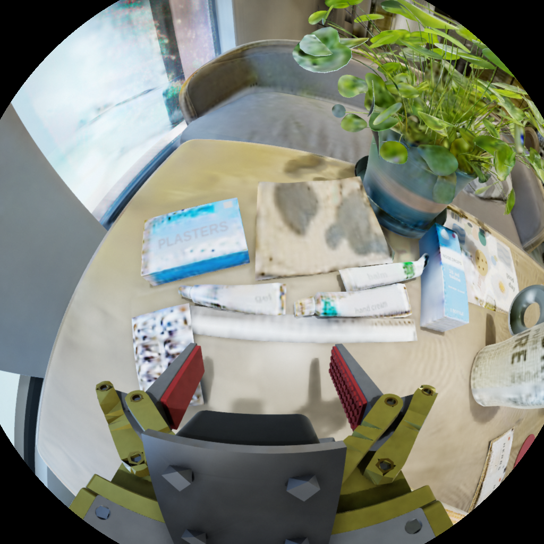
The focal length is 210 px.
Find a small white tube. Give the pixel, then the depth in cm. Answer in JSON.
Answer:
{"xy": [269, 301], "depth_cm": 19.7}

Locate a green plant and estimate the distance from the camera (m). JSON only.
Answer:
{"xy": [427, 154], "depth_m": 0.138}

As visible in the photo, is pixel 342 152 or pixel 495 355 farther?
pixel 342 152

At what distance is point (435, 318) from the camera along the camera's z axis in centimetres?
16.4

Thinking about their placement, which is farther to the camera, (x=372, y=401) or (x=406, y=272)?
(x=406, y=272)

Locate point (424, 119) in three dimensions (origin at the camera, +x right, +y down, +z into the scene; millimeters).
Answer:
(109, -108, 98)

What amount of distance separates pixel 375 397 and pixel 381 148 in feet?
0.565

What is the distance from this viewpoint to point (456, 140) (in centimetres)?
12.2

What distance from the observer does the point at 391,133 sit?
159 millimetres

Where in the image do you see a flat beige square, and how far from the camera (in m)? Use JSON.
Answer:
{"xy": [331, 239], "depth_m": 0.218}

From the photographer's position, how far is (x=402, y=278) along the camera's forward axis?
20.1 cm

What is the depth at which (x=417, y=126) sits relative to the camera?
13.7cm

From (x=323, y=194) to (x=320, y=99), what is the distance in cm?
106.0

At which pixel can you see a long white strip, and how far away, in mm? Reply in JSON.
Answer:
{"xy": [256, 331], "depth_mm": 186}

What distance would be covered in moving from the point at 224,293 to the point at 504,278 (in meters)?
0.436

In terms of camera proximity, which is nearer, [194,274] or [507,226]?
[194,274]

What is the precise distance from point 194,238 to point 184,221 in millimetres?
28

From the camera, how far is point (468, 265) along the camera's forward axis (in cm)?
21.9

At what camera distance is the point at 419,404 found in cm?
6.1

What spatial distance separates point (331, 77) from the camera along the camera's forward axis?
761mm

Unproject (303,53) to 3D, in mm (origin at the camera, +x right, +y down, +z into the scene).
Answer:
(20, -140, 85)
